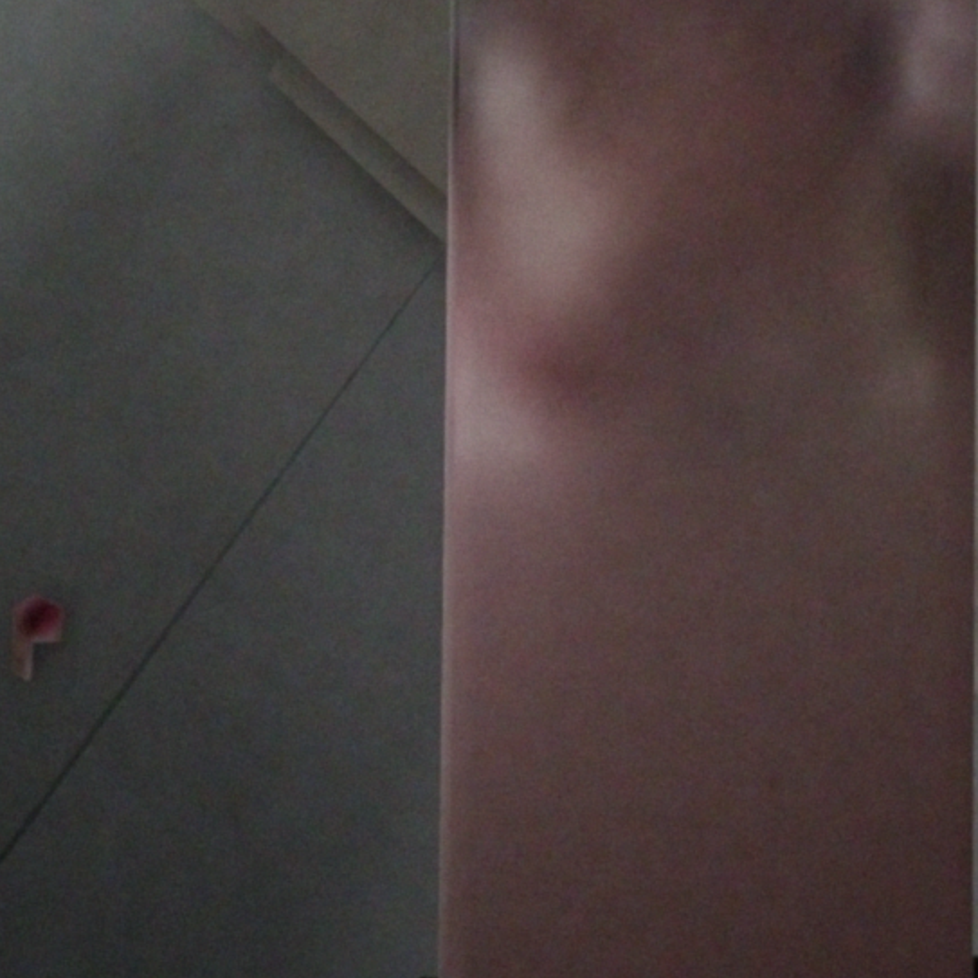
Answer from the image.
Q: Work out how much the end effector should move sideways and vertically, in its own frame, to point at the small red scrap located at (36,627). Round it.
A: left by 13 centimetres / down by 10 centimetres
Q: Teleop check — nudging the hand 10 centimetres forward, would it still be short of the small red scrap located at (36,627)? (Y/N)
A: Y
